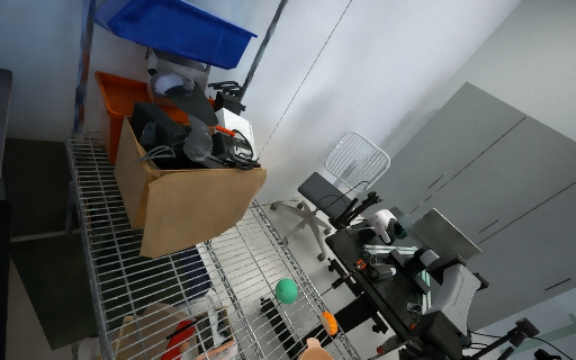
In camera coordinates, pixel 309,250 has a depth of 201.0cm.
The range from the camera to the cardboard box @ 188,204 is 57.7cm.
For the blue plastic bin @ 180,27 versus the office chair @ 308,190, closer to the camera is the blue plastic bin.
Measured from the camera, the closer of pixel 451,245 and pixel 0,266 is pixel 0,266.
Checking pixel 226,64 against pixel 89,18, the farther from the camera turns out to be pixel 226,64.
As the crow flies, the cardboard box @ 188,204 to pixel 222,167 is 16.2cm.
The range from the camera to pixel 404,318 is 81.6cm.
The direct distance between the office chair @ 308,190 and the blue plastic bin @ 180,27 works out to 134.3cm.
